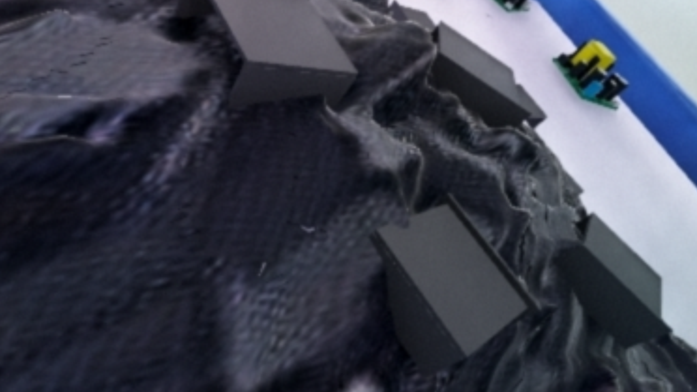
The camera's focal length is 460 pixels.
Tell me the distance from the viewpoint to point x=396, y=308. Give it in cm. roughly 6.6 centimeters
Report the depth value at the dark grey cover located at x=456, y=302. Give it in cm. roughly 6.6 centimeters
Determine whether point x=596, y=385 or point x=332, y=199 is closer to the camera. point x=332, y=199
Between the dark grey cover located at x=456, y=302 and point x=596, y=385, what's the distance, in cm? roughly 5.2 centimeters
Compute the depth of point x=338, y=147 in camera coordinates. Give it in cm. roughly 7.1 centimeters
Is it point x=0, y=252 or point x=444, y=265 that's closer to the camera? point x=0, y=252
